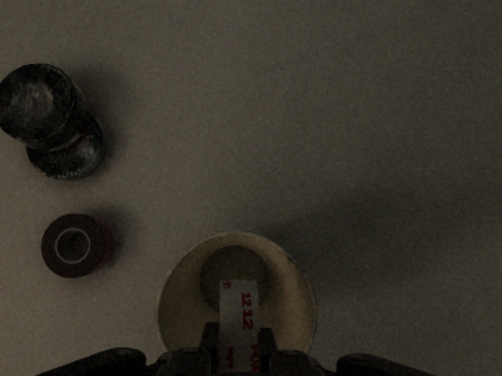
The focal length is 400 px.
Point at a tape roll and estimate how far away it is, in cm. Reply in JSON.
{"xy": [56, 250], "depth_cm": 32.4}
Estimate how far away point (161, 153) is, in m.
0.361
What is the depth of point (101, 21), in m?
0.373
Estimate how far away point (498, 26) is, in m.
0.373
